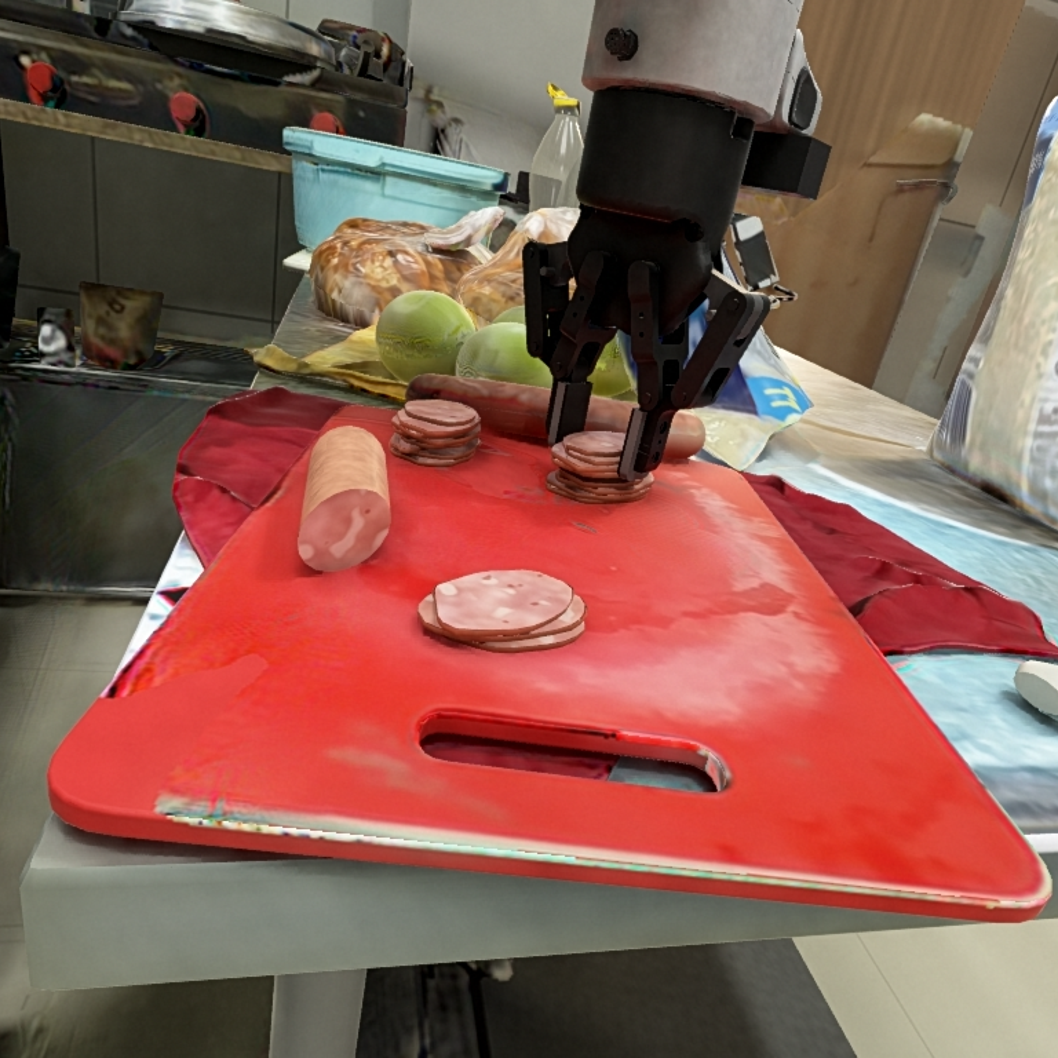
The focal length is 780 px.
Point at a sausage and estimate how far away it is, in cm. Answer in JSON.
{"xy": [338, 492], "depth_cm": 27.5}
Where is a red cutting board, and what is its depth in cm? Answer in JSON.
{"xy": [807, 736], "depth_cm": 24.8}
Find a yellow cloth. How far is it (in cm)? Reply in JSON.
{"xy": [334, 365], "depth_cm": 59.3}
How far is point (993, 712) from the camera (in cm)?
31.2
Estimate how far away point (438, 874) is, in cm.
19.5
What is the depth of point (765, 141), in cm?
38.2
